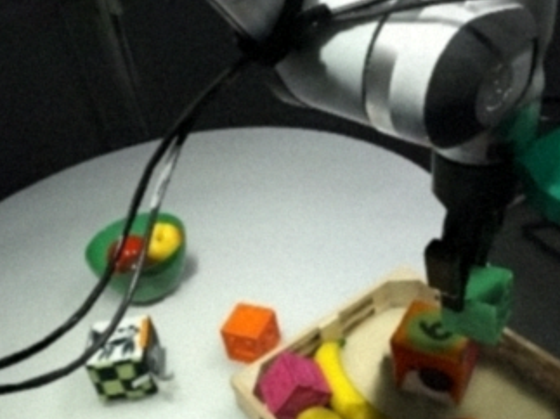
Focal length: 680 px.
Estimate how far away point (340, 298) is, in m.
0.949
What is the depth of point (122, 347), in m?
0.830
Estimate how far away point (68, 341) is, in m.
0.977
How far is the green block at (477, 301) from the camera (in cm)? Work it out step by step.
True size ~ 7.4 cm
Opposite edges: (467, 337), (488, 265)
Size in the image = sqrt((488 - 467)**2 + (337 - 265)**2) = 75 px
Depth = focal length * true size / size in the image = 680 * 7.4 / 75 = 67.1 cm
